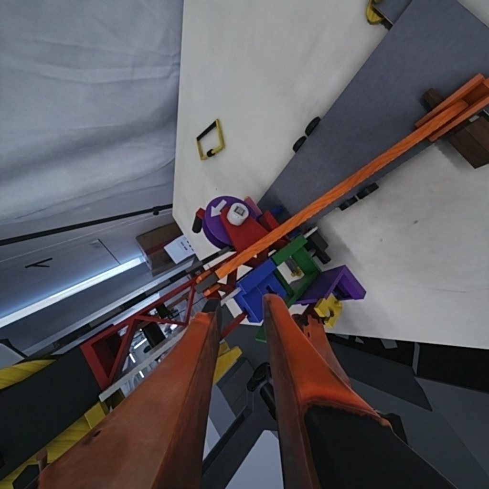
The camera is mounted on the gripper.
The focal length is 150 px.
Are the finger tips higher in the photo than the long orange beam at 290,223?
No.

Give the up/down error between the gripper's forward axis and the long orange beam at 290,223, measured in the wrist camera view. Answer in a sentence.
The gripper's vertical error to the long orange beam, expressed in its own frame, is 1.5 inches up.

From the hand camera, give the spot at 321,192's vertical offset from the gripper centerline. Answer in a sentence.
The up/down move of the end effector in its own frame that lines it up with the spot at 321,192 is 2.0 inches up.

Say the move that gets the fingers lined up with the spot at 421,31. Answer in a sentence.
To center the spot at 421,31 on the tool axis, the gripper moves 5.5 inches right and 7.0 inches up.

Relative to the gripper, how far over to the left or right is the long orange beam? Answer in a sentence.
Lining my fingers up with the long orange beam takes a sideways move of 1.5 inches right.

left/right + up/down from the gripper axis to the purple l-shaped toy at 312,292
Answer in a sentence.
The sideways and vertical offset from the gripper's axis to the purple l-shaped toy at 312,292 is 3.1 inches right and 2.0 inches down.

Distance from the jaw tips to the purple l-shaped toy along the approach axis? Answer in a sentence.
Moving straight along its axis, the tool tip reaches the level of the purple l-shaped toy after 2.9 inches.

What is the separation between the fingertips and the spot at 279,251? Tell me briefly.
Distance from the fingertips to the spot at 279,251: 4.4 inches.

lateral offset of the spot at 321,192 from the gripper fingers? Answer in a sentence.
In the left-right direction, the spot at 321,192 is displaced from the claw by 4.4 inches right.

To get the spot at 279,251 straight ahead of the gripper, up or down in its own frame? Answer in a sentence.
In the tool frame, the vertical direction toward the spot at 279,251 is down.

